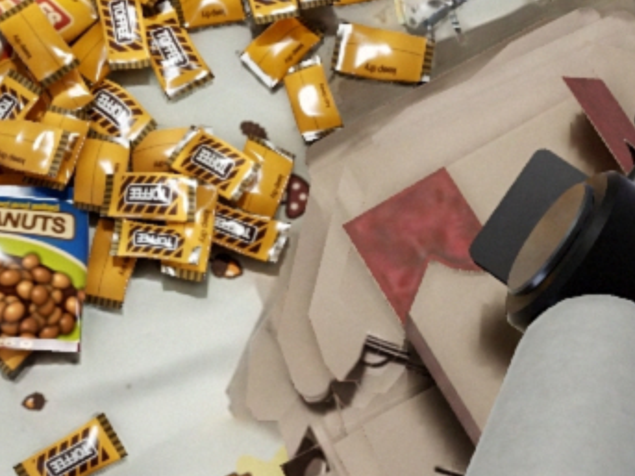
**Figure out the depth difference between the spot at pixel 34,149 and the closer spot at pixel 593,388
(Unit: cm)**
~31.3 centimeters

**Figure out the depth difference between the spot at pixel 267,349 and the closer spot at pixel 604,269
(Unit: cm)**
~27.9 centimeters

**Tell me the distance between the camera and the flat cardboard near 424,152. (Unit: cm)**
~68.4 centimeters

**In three-dimensional space, how far apart are the flat cardboard near 424,152 and the spot at pixel 186,15? (Unit: cm)**
~16.3 centimeters

**What's the camera depth reading for the spot at pixel 186,15? (Unit: cm)**
~70.2 centimeters

